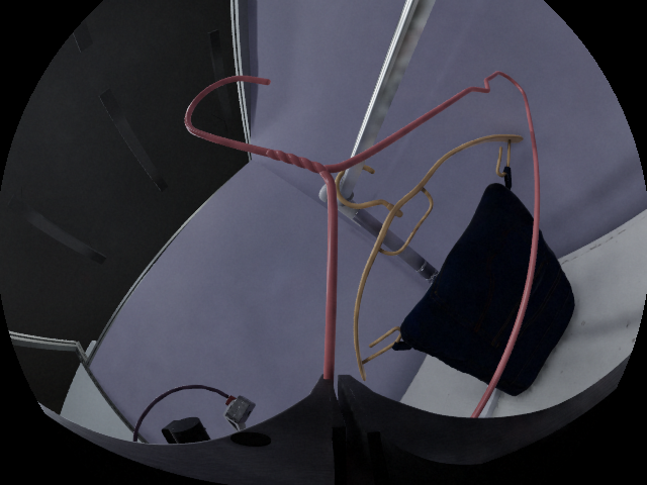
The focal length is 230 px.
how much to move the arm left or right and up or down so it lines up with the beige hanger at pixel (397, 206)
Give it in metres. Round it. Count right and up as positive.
(0.09, 0.04)
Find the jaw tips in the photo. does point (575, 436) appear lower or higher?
lower
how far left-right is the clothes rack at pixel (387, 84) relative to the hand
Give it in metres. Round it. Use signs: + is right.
0.05
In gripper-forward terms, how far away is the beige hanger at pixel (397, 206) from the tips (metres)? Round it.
0.21
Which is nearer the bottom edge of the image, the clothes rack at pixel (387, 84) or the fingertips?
the fingertips
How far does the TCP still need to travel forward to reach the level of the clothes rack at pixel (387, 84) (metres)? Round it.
0.11
